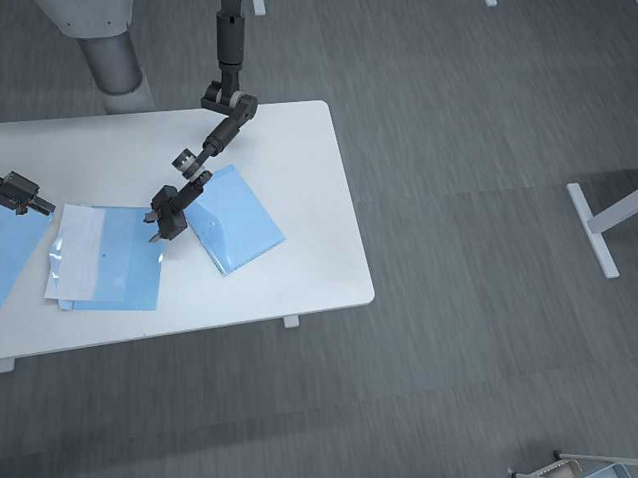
The light blue document pouch at pixel column 237, row 215 and pixel column 167, row 158 are 0.32 m apart.
Pixel column 165, row 124 and pixel column 311, row 332 are 1.13 m apart.
Pixel column 122, row 426 and pixel column 29, row 142 are 1.18 m apart.
Pixel column 293, row 219 and pixel column 468, row 298 are 1.23 m apart.
